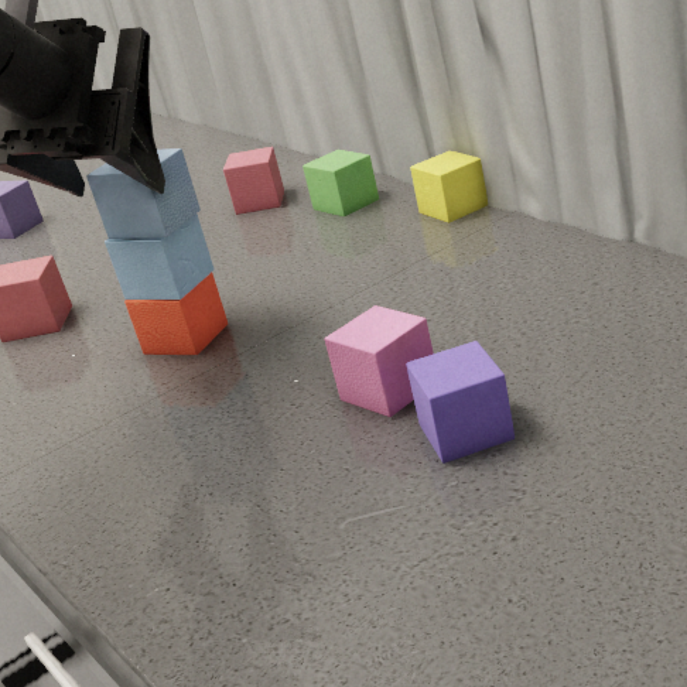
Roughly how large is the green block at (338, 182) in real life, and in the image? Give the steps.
Real span ≈ 7.3 cm
Endpoints: (309, 190), (374, 174)
Apparent span = sqrt((374 - 309)^2 + (190 - 174)^2) = 67 px
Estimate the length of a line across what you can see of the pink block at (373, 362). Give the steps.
Real span ≈ 7.6 cm
Endpoints: (359, 407), (391, 309)
Apparent span = sqrt((391 - 359)^2 + (407 - 309)^2) = 103 px
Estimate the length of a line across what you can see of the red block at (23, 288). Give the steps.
Real span ≈ 7.4 cm
Endpoints: (18, 261), (33, 336)
Apparent span = sqrt((33 - 18)^2 + (336 - 261)^2) = 76 px
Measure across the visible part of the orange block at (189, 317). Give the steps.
Real span ≈ 7.6 cm
Endpoints: (137, 334), (223, 307)
Apparent span = sqrt((223 - 137)^2 + (334 - 307)^2) = 90 px
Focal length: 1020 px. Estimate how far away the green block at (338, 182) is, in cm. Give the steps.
Depth = focal length * real span / apparent span = 1020 * 7.3 / 67 = 111.1 cm
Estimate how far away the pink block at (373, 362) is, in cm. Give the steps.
Depth = focal length * real span / apparent span = 1020 * 7.6 / 103 = 75.3 cm
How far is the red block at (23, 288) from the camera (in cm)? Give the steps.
Depth = focal length * real span / apparent span = 1020 * 7.4 / 76 = 99.3 cm
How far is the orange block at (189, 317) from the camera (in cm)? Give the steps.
Depth = focal length * real span / apparent span = 1020 * 7.6 / 90 = 86.1 cm
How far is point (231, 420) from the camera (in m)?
0.766
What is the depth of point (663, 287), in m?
0.850
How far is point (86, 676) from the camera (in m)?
0.787
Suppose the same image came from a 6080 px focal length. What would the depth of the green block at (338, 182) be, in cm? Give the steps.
Depth = focal length * real span / apparent span = 6080 * 7.3 / 67 = 662.4 cm
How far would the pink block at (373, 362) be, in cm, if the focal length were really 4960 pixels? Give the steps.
Depth = focal length * real span / apparent span = 4960 * 7.6 / 103 = 366.0 cm
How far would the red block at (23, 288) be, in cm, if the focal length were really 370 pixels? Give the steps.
Depth = focal length * real span / apparent span = 370 * 7.4 / 76 = 36.0 cm
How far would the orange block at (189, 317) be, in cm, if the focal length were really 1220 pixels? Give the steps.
Depth = focal length * real span / apparent span = 1220 * 7.6 / 90 = 103.0 cm
